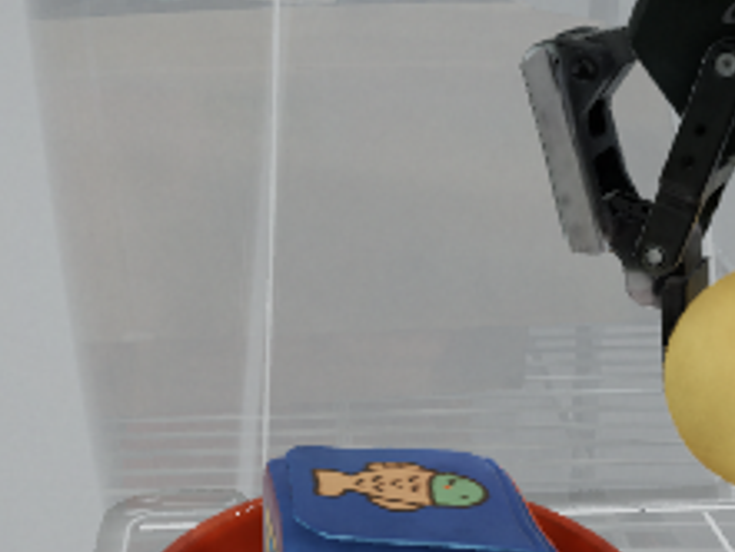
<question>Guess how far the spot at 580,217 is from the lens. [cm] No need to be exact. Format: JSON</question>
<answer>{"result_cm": 36}</answer>
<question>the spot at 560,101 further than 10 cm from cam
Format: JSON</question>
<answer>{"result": true}</answer>
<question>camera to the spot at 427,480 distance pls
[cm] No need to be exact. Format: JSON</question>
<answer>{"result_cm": 38}</answer>
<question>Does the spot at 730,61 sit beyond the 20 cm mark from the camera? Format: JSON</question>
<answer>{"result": true}</answer>
